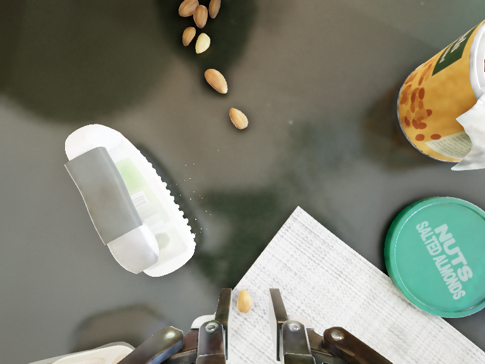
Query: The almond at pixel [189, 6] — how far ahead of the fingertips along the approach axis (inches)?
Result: 1.4 inches
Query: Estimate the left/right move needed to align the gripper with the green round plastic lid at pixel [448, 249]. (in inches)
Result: Right 5.8 inches
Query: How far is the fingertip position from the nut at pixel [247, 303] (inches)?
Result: 0.5 inches
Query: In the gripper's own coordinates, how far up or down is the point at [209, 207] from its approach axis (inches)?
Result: Up 2.4 inches
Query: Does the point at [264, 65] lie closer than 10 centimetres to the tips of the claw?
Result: Nope
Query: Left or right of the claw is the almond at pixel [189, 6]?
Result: Left
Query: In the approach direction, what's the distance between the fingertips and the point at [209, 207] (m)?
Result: 0.026 metres
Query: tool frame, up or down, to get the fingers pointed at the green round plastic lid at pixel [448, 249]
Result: Up
